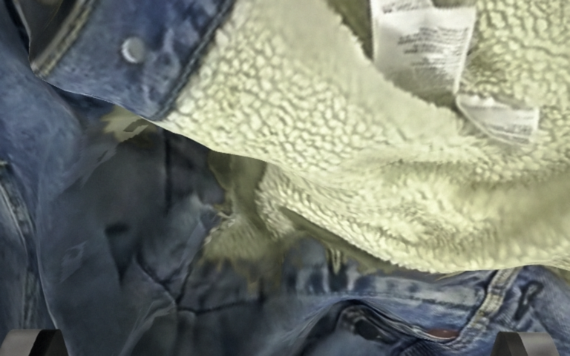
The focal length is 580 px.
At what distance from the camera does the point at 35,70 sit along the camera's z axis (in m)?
0.215

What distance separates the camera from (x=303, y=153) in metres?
0.245

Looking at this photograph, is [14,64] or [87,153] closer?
[14,64]

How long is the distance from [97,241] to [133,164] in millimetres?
58

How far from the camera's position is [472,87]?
271mm

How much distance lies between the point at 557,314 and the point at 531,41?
19.7cm

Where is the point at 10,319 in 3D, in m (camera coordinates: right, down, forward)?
(-0.160, 0.082, 0.338)

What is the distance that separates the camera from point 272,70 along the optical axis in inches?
8.74

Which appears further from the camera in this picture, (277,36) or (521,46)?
(521,46)

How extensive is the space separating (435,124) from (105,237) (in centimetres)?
19.2

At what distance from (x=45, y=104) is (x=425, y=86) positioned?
0.621ft

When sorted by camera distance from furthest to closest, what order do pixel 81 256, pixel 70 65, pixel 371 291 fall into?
pixel 371 291, pixel 81 256, pixel 70 65

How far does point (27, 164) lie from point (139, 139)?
0.066m

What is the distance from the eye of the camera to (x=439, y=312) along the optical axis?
1.175 feet

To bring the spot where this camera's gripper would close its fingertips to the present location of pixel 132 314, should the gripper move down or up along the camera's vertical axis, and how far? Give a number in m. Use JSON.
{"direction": "down", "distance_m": 0.051}

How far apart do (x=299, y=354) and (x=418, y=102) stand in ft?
0.632

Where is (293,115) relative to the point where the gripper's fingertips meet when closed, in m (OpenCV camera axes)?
(0.005, -0.051, 0.136)

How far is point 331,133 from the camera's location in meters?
0.238

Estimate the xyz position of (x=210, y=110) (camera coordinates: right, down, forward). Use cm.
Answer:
(-2.9, -2.6, 22.5)

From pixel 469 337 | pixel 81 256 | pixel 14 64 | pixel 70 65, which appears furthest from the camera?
pixel 469 337

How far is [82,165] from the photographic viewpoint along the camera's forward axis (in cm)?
32.0

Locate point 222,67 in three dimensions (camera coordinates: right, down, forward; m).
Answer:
(-0.024, -0.042, 0.220)

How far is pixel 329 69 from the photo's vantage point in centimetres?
23.0

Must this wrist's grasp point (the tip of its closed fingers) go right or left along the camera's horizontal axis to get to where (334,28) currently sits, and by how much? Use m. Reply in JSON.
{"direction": "right", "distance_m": 0.021}

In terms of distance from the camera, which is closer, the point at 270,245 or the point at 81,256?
the point at 81,256

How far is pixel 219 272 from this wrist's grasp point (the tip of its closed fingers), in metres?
0.285

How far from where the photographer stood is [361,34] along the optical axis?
0.239 metres
